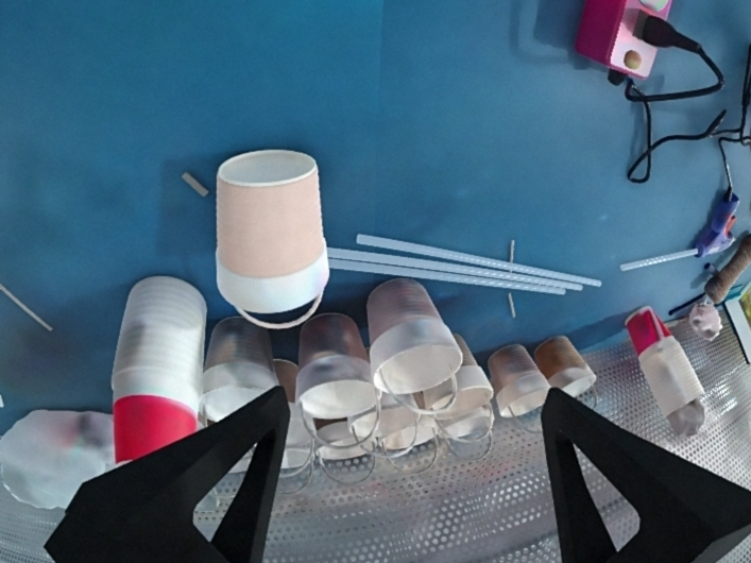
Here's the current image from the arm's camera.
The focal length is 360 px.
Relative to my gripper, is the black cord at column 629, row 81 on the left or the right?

right

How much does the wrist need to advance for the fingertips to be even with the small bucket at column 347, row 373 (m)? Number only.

0.13

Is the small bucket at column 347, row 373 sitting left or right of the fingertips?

left

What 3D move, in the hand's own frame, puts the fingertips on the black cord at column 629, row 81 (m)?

0.14 right, 0.13 up, 0.14 forward

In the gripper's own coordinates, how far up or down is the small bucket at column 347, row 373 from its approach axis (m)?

0.09 down

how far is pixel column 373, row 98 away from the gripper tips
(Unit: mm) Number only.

171

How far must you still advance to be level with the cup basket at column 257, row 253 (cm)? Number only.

8

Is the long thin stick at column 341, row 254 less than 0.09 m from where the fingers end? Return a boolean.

False

